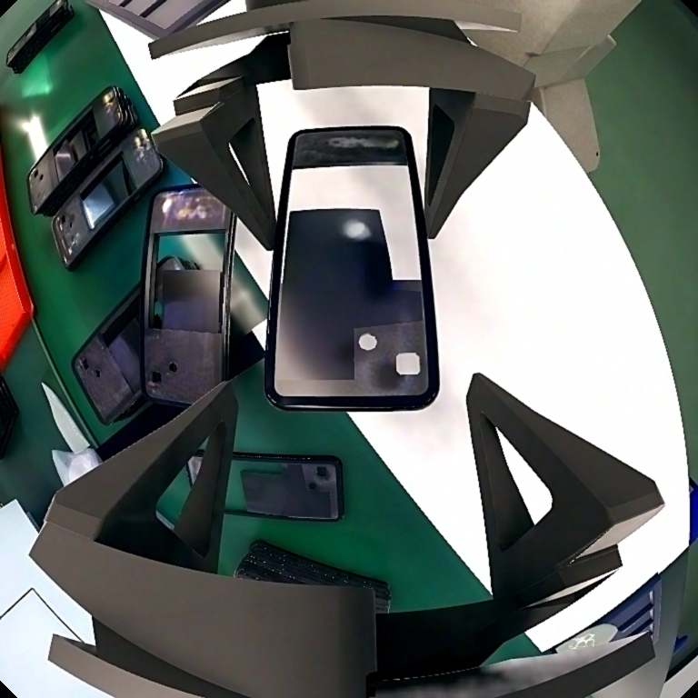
Prompt: Give me the depth of the black housing located at 351,264. I need it in mm. Reply in plain English.
Response: 142 mm or so.

Prompt: From this vantage point, how far off is point 314,87 in mm? Reply in plain English.
Response: It's roughly 70 mm from the lens.

Prompt: What distance is there between point 493,354 and the black housing located at 351,264 in mm? Reply in plain English.
Response: roughly 177 mm

Prompt: closest to cam between point 493,354 and point 327,356? Reply in plain English.
Response: Should be point 327,356.

Prompt: I want to know how far point 672,453 is from the camera. I need it in mm. Reply in plain English.
Response: 265 mm from the camera.

Prompt: Give an estimate of the distance between point 327,356 and point 672,453. I need it in mm. Reply in plain English.
Response: Roughly 462 mm.

